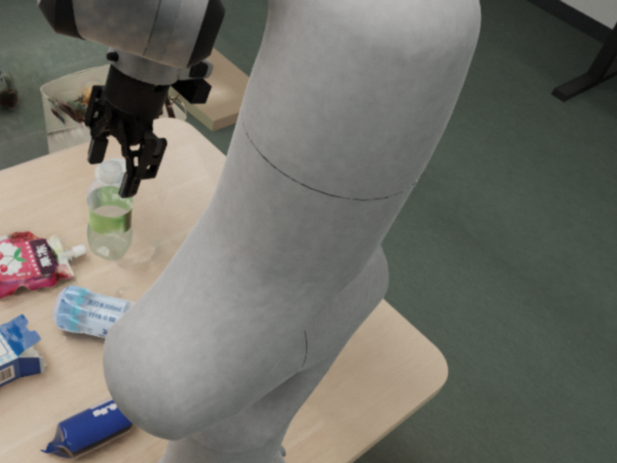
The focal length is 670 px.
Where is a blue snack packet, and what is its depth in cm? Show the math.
Location: (104, 422)
Endpoints: (75, 414), (93, 449)
Size in the image = √((93 - 75)² + (449 - 414)²) = 39 px
Physical size ≈ 4.5 cm
Depth = focal length × physical size / size in the image = 670 × 4.5 / 39 = 77.3 cm
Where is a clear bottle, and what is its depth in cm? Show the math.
Location: (105, 241)
Endpoints: (87, 218), (132, 218)
Size in the image = 132 - 87 = 45 px
Physical size ≈ 6.2 cm
Depth = focal length × physical size / size in the image = 670 × 6.2 / 45 = 92.3 cm
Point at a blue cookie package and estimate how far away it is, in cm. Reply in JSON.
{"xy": [11, 352], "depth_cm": 81.5}
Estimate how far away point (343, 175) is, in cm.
33.7
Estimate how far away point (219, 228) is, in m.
0.411
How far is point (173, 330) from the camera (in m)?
0.435
